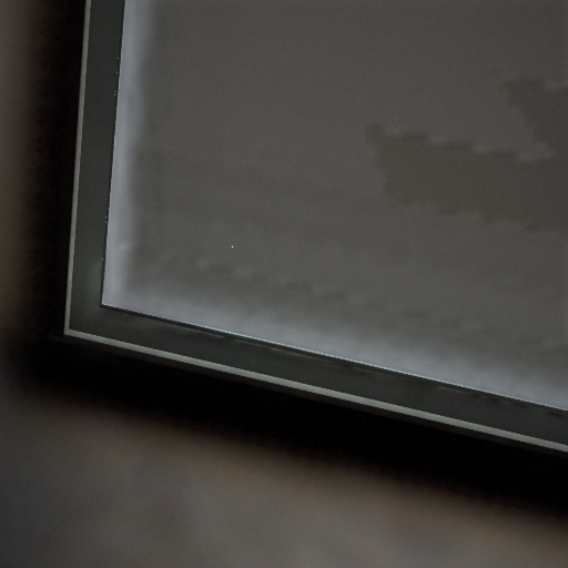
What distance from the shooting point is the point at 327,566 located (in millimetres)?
3056

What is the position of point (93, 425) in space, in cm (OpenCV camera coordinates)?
(-38.1, 28.3, 307.5)

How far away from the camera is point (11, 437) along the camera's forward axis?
3144 millimetres

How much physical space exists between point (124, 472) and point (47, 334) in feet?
1.068

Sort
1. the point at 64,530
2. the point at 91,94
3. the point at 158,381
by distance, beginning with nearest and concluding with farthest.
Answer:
the point at 91,94
the point at 158,381
the point at 64,530

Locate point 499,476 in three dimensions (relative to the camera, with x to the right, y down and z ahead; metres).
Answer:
(0.402, 0.359, 2.866)

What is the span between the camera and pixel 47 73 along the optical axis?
2.788m

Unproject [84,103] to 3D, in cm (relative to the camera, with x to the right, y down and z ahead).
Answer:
(-36.6, -33.1, 282.1)

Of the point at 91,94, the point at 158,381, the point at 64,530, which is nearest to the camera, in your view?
the point at 91,94

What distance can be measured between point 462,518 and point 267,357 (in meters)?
0.480

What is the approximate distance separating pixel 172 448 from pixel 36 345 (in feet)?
1.109

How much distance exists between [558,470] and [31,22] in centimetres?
125.8

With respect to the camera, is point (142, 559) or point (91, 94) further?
point (142, 559)

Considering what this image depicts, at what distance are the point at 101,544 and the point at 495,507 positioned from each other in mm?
840

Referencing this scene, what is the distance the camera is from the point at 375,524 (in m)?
2.985

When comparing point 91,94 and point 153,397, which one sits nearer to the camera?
point 91,94

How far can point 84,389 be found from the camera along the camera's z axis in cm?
304.6

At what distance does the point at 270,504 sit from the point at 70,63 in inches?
37.12

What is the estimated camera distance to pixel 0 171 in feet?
9.507

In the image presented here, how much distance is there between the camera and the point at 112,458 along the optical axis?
3.095 m

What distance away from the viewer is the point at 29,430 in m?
3.125

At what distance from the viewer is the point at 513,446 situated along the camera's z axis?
2836 mm
